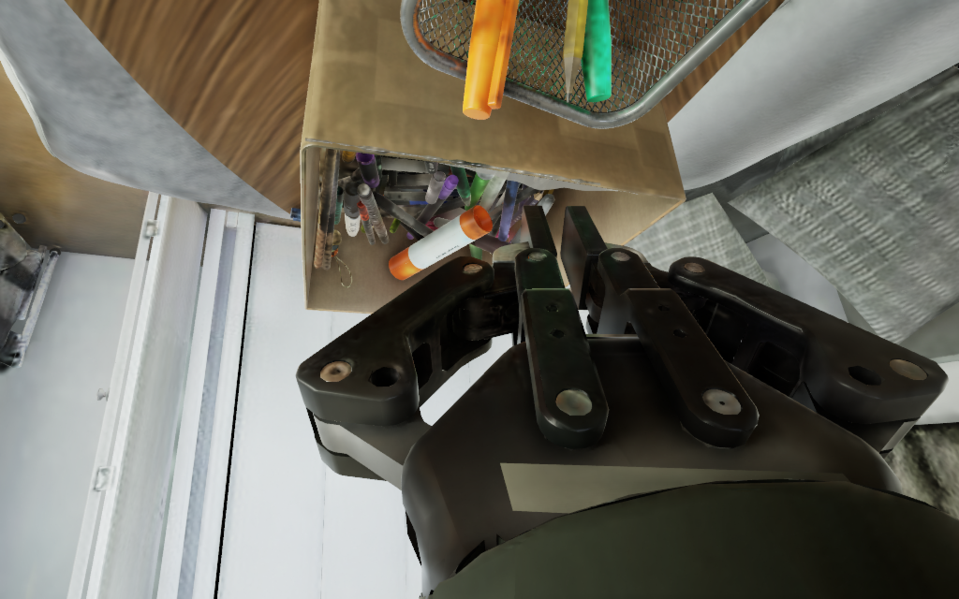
Compared with the jaws, the mesh container seen at (627, 114) is off to the right.
The lateral move that lines the hand up with the glue stick is 0.05 metres to the left.
Along the gripper's pointing direction, the glue stick lies ahead of the fingertips by 0.17 metres.
The along-axis distance from the fingertips to the blue pen seen at (508, 203) works out to 0.16 metres.
